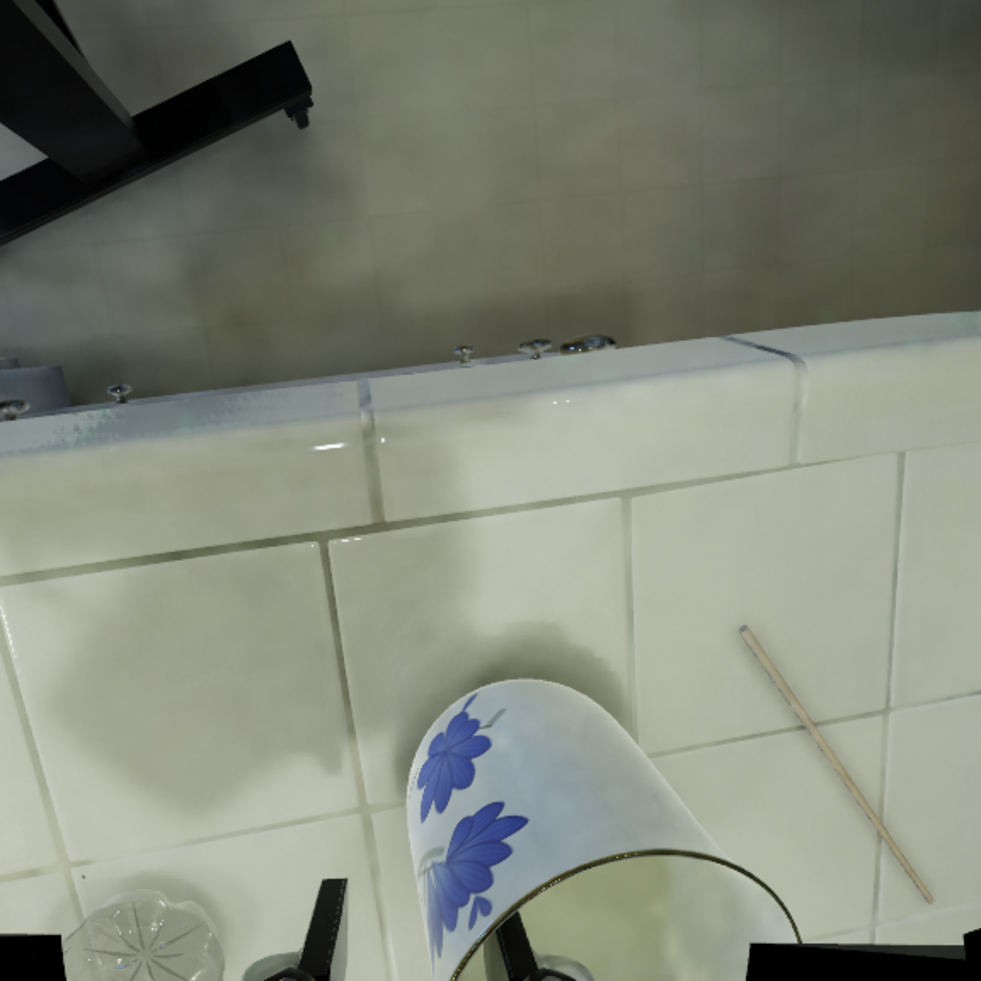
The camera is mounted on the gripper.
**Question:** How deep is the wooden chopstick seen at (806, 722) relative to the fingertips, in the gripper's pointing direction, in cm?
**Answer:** Looks like 8.6cm.

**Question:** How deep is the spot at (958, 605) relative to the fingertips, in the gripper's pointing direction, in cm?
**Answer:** Looks like 8.3cm.

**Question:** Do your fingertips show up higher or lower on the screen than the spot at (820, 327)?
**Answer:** The fingertips are lower in the shot.

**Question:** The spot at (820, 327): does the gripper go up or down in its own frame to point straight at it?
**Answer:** Shift up.

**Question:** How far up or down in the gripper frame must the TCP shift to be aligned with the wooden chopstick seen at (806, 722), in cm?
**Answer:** Go 2.4cm up.

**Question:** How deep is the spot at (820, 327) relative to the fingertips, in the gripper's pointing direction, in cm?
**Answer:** Looks like 8.7cm.

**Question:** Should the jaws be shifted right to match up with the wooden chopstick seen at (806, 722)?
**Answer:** Yes

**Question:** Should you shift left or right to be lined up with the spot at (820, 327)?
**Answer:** Going by the photo, right.

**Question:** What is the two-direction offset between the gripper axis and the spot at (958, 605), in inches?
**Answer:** Shift 8.9in right and 2.8in up.

